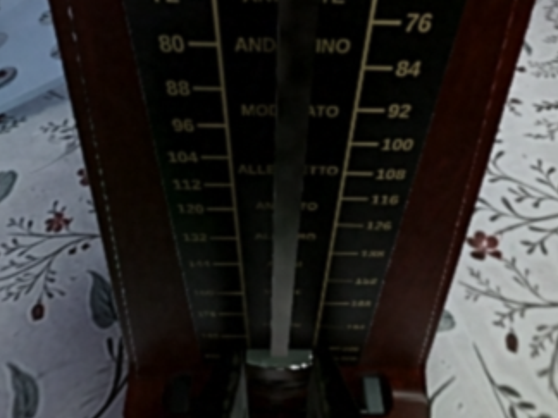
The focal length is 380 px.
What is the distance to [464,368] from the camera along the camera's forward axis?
0.174m

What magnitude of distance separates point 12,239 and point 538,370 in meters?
0.261

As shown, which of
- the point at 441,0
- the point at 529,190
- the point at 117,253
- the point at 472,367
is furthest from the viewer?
the point at 529,190

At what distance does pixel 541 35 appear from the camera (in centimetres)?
32.9

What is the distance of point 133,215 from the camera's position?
0.199ft

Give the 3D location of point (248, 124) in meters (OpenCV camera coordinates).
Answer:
(-0.004, -0.011, 0.046)

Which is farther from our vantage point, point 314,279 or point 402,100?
point 314,279

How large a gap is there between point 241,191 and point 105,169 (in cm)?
2.0

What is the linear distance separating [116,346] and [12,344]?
46 mm

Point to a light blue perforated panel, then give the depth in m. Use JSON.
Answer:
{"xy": [31, 49], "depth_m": 0.246}

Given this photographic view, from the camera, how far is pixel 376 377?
111mm

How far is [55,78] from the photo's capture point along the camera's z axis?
229 mm

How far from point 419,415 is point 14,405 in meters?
0.157

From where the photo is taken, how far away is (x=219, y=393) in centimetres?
7.7

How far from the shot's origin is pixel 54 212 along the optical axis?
21.2 cm

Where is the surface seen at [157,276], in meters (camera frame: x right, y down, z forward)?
(-0.024, 0.012, 0.073)

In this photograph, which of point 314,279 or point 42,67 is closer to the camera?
point 314,279

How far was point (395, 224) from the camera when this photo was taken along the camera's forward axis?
0.060 m
